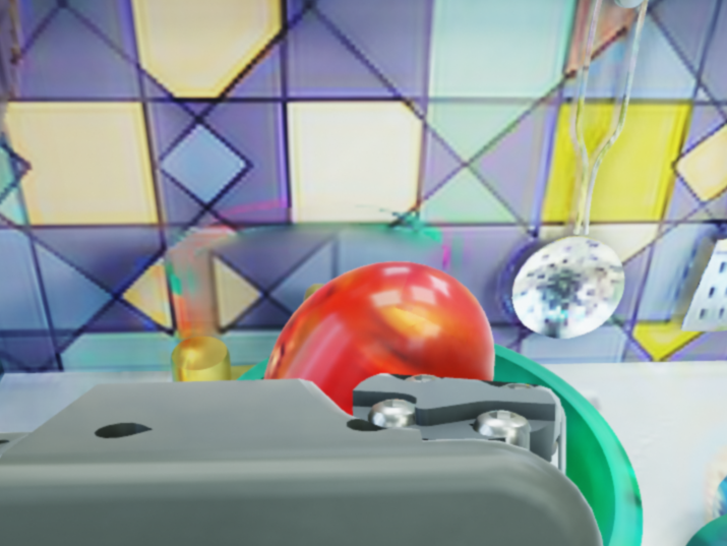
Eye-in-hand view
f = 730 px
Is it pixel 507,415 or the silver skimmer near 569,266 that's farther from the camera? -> the silver skimmer near 569,266
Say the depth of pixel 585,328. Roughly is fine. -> 0.31 metres
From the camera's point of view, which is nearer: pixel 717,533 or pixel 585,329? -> pixel 717,533
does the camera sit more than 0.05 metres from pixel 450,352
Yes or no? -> yes
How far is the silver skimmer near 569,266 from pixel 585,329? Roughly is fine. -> 0.03 metres
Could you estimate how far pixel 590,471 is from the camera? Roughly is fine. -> 0.18 metres
